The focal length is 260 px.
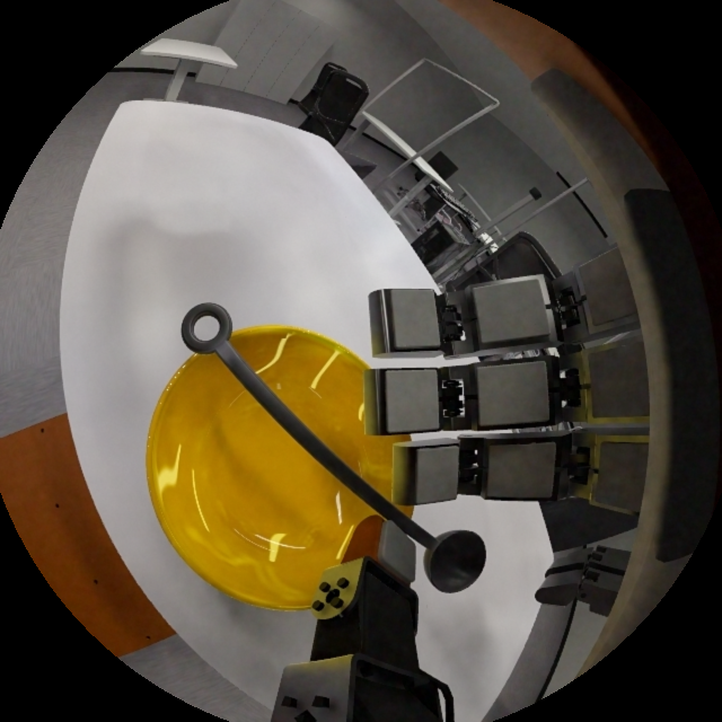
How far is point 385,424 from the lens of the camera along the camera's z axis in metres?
0.108

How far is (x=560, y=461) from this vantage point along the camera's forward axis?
0.291ft

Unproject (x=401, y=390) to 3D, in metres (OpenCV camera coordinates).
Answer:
(0.017, 0.012, 0.109)

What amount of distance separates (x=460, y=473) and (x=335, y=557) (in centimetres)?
8.6

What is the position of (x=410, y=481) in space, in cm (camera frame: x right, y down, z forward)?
(2.2, 5.4, 10.9)

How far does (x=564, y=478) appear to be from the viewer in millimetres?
89

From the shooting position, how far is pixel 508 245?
3.849ft

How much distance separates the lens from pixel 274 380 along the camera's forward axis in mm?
160

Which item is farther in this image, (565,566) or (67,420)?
(67,420)

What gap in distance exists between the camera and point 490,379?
10.6cm

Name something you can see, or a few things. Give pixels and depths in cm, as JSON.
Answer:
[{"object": "black spoon", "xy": [458, 557], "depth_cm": 12.7}]

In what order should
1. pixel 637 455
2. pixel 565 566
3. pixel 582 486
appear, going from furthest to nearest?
pixel 565 566
pixel 582 486
pixel 637 455

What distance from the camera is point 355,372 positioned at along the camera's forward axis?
0.170 metres

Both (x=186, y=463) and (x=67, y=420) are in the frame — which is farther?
(x=67, y=420)

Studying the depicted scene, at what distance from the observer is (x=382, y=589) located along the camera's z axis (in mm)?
68

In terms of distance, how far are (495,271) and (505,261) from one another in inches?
3.51

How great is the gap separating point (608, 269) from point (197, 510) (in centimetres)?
20.7

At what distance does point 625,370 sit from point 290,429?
129mm
